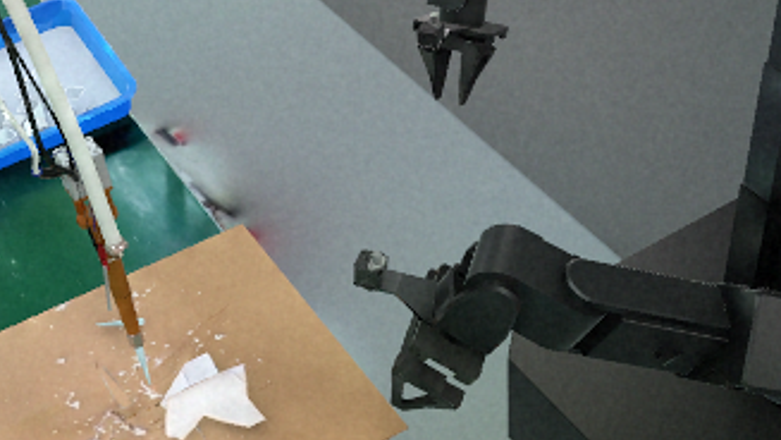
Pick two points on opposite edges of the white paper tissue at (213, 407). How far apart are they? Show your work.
Real size ≈ 9.5 cm
Opposite edges: (165, 426), (248, 394)
Apparent size = √((248 - 165)² + (426 - 394)²) = 89 px
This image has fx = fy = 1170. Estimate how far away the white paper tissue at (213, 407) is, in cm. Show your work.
Distance = focal length · real size / apparent size = 1170 · 9.5 / 89 = 124.9 cm
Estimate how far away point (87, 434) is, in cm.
125.2
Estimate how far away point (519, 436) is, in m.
1.966
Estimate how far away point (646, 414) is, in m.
1.757
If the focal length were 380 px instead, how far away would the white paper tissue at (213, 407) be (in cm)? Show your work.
Distance = focal length · real size / apparent size = 380 · 9.5 / 89 = 40.6 cm
